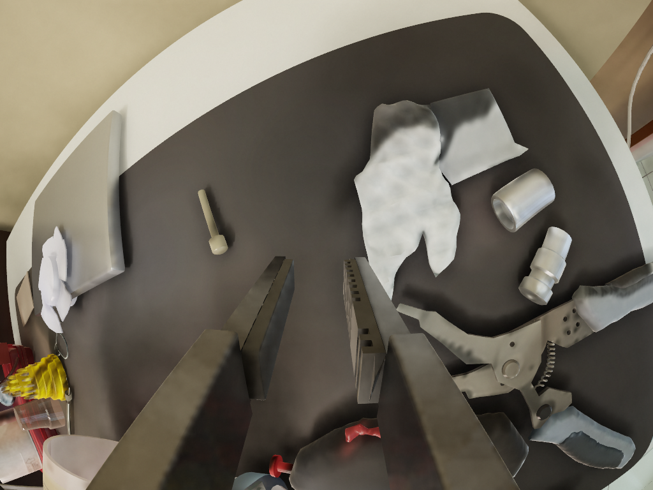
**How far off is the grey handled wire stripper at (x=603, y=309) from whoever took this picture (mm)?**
86 mm

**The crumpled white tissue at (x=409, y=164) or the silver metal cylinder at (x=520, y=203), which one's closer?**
The silver metal cylinder

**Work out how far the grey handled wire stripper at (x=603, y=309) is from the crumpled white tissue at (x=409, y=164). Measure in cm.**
12.1 cm

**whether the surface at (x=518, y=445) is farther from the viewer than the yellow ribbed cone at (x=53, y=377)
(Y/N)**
N

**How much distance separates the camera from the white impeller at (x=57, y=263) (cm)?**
16.7 cm

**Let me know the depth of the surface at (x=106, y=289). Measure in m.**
0.175 m

